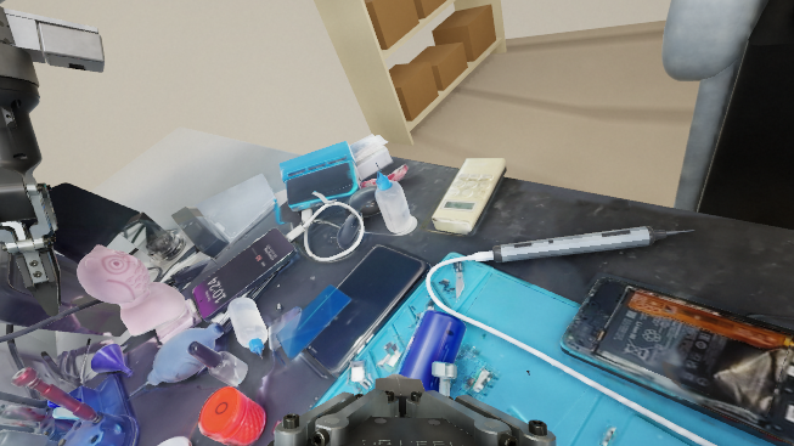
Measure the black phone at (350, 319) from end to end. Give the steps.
True size ≈ 14.8 cm
Endpoints: (316, 359), (406, 255)
Apparent size = sqrt((406 - 316)^2 + (359 - 255)^2) = 138 px
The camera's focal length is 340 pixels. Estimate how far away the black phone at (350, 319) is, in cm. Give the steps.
Distance = focal length * true size / apparent size = 340 * 14.8 / 138 = 36.5 cm
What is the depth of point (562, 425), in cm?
24.0
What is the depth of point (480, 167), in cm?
42.9
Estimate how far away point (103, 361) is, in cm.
46.1
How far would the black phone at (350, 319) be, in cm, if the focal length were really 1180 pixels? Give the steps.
Distance = focal length * true size / apparent size = 1180 * 14.8 / 138 = 126.6 cm
